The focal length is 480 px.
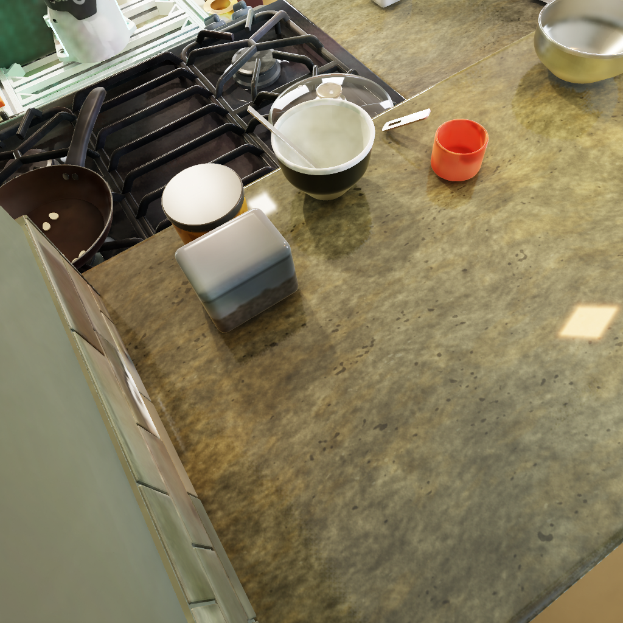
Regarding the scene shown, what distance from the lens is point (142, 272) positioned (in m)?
0.51

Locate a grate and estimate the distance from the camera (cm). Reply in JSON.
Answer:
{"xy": [149, 166], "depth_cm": 73.1}

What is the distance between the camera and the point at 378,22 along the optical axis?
957mm

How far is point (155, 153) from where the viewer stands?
0.85 m

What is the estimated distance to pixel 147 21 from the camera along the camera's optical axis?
1.22 metres

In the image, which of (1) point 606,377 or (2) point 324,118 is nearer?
(1) point 606,377

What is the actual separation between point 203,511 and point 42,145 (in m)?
0.80

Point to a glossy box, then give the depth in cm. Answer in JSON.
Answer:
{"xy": [258, 267], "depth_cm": 40.8}

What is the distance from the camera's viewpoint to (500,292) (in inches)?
17.95

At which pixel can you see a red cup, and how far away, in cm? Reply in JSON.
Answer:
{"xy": [466, 154], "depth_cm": 48.9}

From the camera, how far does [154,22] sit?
114.3cm

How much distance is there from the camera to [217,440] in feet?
1.35

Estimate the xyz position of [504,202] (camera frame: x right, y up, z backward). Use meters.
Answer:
(0.203, 0.115, -0.506)

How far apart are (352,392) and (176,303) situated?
0.654 feet

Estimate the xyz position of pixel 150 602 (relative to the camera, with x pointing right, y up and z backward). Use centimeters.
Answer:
(-7.1, -12.9, -21.3)

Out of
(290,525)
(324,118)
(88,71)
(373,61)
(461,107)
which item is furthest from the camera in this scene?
(88,71)

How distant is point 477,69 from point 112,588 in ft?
2.17

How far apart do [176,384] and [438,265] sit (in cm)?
27.7

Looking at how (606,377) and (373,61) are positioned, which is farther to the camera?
(373,61)

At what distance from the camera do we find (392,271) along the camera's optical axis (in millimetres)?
478
